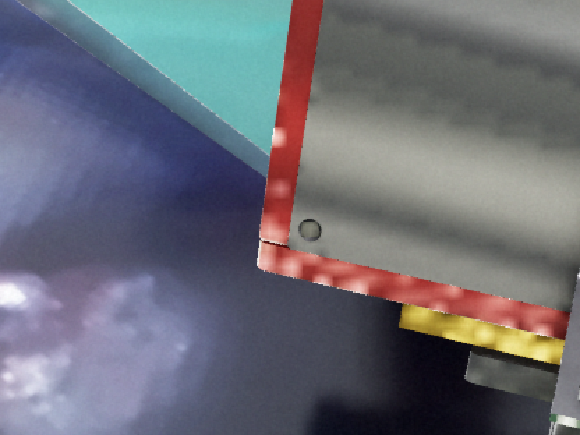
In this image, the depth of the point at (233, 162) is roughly 33.7 cm.
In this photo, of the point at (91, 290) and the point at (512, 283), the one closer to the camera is the point at (512, 283).
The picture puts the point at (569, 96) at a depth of 20.8 cm.
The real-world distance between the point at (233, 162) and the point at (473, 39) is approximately 13.7 cm.
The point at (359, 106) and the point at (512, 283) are 4.4 cm apart.
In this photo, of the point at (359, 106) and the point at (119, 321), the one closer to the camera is the point at (359, 106).
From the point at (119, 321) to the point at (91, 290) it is 1.3 cm.
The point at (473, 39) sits 21.0 cm from the camera.
